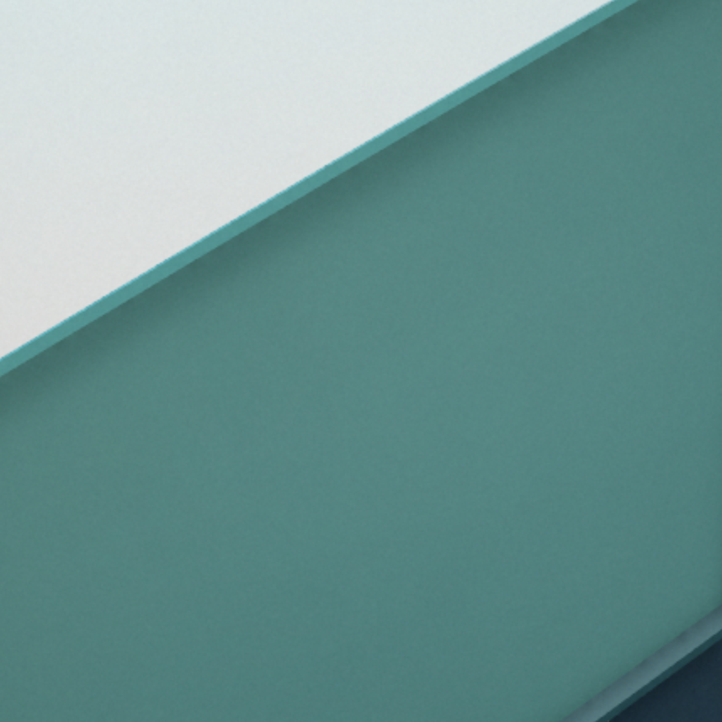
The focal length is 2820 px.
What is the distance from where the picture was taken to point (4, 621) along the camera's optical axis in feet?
0.768

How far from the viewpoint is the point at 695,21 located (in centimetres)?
25.3

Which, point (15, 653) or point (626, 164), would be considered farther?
point (626, 164)

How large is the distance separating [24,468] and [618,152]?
0.065 meters

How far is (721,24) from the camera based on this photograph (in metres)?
0.256

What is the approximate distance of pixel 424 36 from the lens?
236 millimetres

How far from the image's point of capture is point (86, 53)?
0.237 meters

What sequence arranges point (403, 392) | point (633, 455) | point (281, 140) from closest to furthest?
point (281, 140), point (403, 392), point (633, 455)

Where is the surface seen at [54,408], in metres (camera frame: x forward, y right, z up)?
(0.224, -0.024, -0.004)

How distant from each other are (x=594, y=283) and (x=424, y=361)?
2.1 centimetres

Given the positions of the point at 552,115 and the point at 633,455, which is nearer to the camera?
the point at 552,115

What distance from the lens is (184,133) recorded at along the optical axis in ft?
0.751

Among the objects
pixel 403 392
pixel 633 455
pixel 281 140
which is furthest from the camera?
pixel 633 455

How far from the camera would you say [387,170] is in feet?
0.772

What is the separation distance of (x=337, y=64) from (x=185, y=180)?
18mm

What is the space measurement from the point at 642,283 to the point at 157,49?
0.059 metres

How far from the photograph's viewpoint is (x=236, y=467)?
0.244m

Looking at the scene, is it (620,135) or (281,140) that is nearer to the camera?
(281,140)

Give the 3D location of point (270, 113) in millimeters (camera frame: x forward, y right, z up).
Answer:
(230, -7, 20)

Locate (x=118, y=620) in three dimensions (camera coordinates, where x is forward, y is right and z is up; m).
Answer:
(0.245, -0.021, -0.022)

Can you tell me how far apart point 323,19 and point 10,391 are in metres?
0.044

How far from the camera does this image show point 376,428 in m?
0.254

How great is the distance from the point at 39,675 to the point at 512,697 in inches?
2.80
